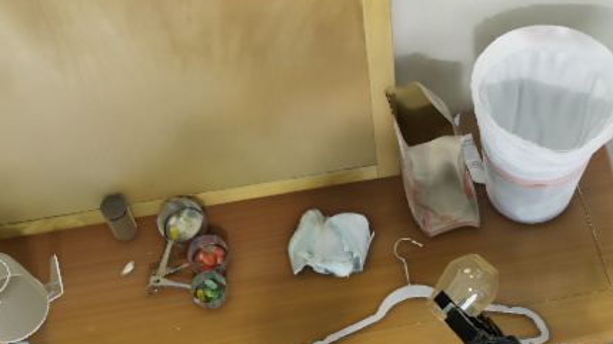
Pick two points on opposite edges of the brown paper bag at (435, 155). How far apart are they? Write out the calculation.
Physical size ≈ 14.3 cm
Endpoints: (400, 163), (475, 148)
Apparent size = sqrt((475 - 400)^2 + (163 - 148)^2) = 76 px
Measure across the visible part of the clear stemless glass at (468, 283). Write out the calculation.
Physical size ≈ 11.5 cm
Endpoints: (436, 316), (489, 264)
Apparent size = sqrt((489 - 436)^2 + (316 - 264)^2) = 74 px
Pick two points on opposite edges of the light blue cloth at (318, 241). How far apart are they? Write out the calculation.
Physical size ≈ 14.1 cm
Endpoints: (290, 240), (368, 245)
Apparent size = sqrt((368 - 290)^2 + (245 - 240)^2) = 78 px
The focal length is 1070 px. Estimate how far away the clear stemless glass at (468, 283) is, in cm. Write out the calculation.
Distance from the camera = focal length * physical size / apparent size = 1070 * 11.5 / 74 = 166.3 cm
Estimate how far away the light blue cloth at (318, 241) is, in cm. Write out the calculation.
Distance from the camera = focal length * physical size / apparent size = 1070 * 14.1 / 78 = 193.4 cm
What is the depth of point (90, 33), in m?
1.549
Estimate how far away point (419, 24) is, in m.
1.807
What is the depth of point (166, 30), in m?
1.571
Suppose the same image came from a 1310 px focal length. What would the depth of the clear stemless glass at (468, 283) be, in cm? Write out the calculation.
Distance from the camera = focal length * physical size / apparent size = 1310 * 11.5 / 74 = 203.6 cm
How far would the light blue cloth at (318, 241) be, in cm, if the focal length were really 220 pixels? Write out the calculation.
Distance from the camera = focal length * physical size / apparent size = 220 * 14.1 / 78 = 39.8 cm
